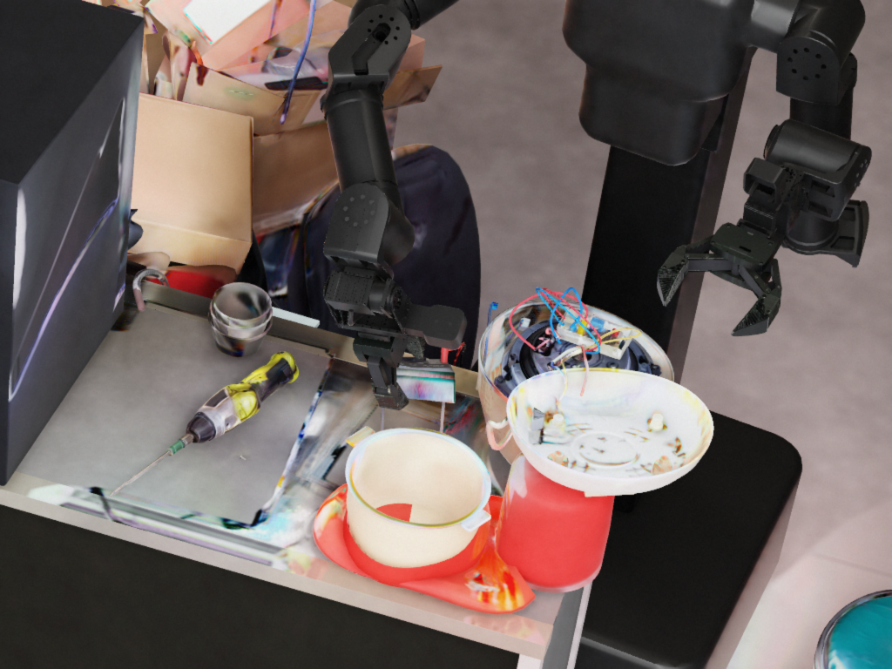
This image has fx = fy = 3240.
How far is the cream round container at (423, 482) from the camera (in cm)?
426.0
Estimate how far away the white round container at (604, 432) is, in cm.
425.6
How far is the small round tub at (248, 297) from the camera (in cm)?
460.4
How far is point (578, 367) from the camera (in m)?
4.389
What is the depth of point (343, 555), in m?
4.306
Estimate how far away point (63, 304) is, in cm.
434.2
